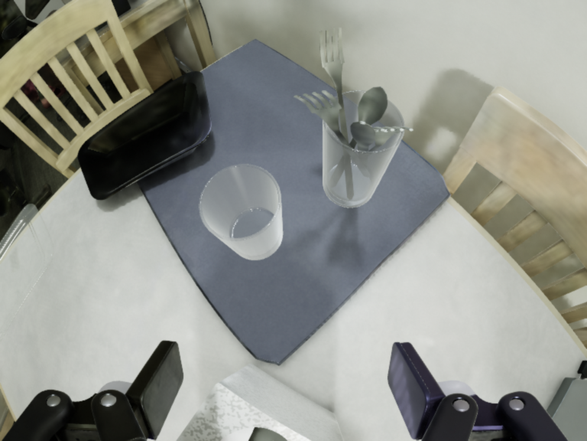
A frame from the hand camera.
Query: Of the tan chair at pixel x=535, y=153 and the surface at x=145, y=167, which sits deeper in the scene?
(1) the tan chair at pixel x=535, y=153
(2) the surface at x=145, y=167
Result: 2
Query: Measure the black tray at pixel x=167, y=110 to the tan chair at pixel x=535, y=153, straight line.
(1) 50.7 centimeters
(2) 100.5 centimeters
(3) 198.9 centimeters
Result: 1
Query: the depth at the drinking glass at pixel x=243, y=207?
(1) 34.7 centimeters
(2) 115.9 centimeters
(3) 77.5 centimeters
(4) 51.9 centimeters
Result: 1
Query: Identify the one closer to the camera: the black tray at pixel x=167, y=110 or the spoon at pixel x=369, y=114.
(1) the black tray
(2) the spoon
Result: 2
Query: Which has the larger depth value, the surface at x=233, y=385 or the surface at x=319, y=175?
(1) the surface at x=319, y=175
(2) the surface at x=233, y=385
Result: 1
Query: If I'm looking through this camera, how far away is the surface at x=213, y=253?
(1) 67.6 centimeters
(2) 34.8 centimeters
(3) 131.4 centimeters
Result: 2
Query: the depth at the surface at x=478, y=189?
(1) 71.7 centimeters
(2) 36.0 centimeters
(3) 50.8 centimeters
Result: 3
